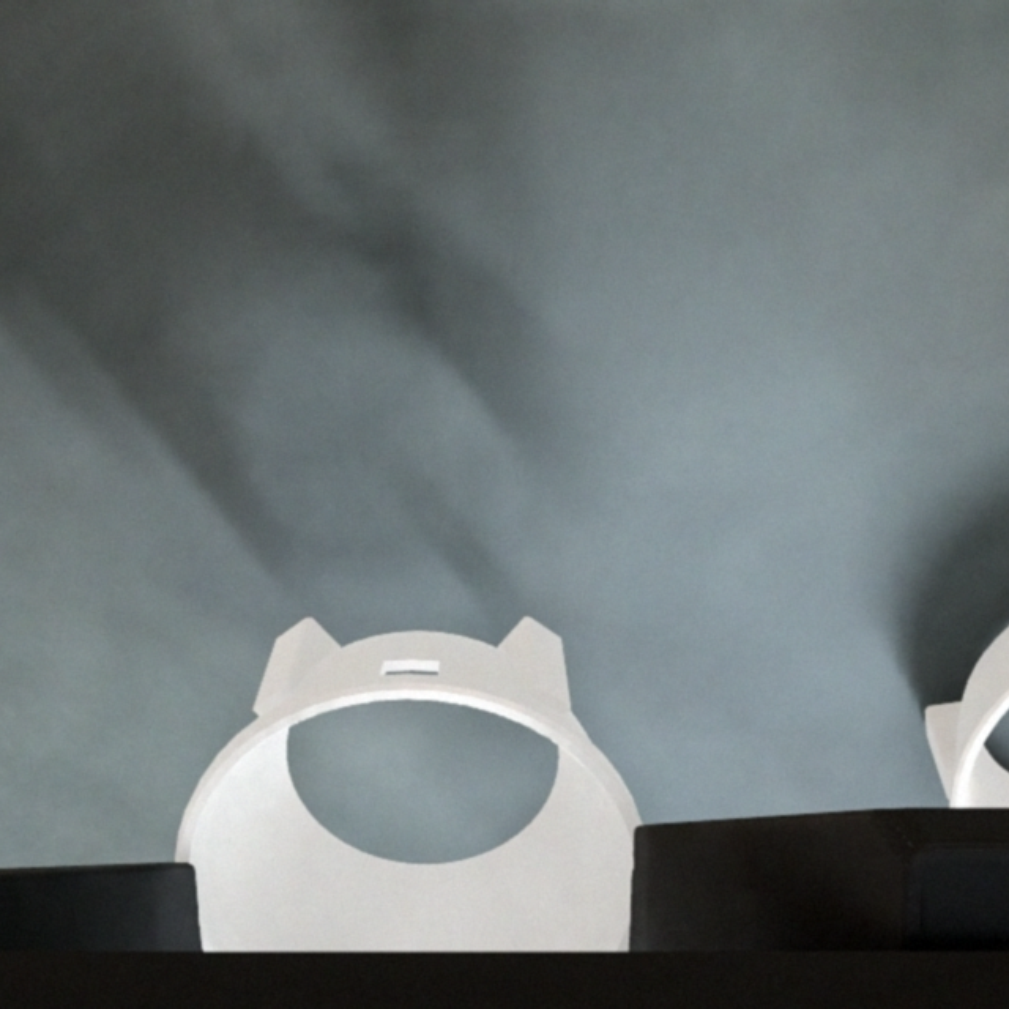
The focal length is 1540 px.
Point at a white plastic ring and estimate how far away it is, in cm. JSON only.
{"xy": [546, 872], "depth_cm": 14.1}
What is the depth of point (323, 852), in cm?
14.4
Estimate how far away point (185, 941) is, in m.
0.122
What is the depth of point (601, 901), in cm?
13.2
